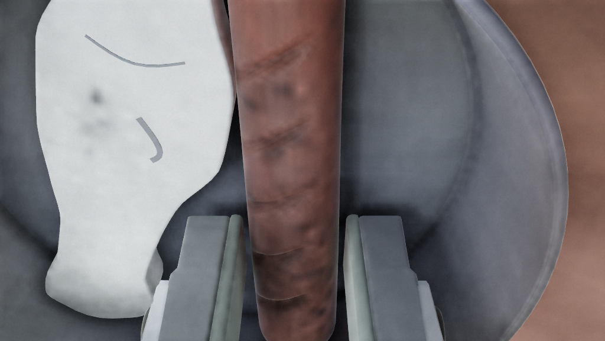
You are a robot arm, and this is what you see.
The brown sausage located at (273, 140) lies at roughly 9.0 cm from the camera.
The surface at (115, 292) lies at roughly 12.2 cm from the camera.
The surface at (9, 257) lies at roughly 12.1 cm from the camera.
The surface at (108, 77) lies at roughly 8.8 cm from the camera.
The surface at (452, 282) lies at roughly 11.3 cm from the camera.
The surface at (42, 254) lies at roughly 12.9 cm from the camera.
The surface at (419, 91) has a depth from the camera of 10.4 cm.
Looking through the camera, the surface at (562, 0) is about 9.9 cm away.
